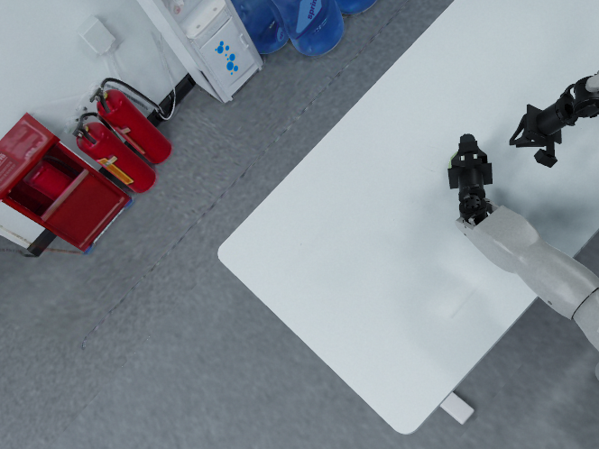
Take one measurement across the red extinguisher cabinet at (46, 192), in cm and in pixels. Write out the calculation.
Physical size ≈ 34.8 cm
Opposite edges: (26, 217), (77, 155)
Size in pixels = √((77 − 26)² + (217 − 155)²) = 80 px
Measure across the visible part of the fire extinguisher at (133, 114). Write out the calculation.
Physical size ≈ 47.6 cm
Opposite edges: (100, 84), (171, 148)
Size in pixels = √((171 − 100)² + (148 − 84)²) = 96 px
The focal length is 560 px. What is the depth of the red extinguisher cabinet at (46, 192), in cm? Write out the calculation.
Distance from the camera = focal length × physical size ÷ size in pixels = 560 × 34.8 ÷ 80 = 243.6 cm
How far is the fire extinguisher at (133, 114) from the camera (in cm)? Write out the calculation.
Distance from the camera = focal length × physical size ÷ size in pixels = 560 × 47.6 ÷ 96 = 277.7 cm
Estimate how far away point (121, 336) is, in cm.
259.0
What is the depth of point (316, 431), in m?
2.194
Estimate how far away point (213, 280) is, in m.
2.549
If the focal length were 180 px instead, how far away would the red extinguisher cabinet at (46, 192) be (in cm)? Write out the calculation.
Distance from the camera = focal length × physical size ÷ size in pixels = 180 × 34.8 ÷ 80 = 78.3 cm
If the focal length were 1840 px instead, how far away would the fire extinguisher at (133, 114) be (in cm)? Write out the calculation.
Distance from the camera = focal length × physical size ÷ size in pixels = 1840 × 47.6 ÷ 96 = 912.3 cm
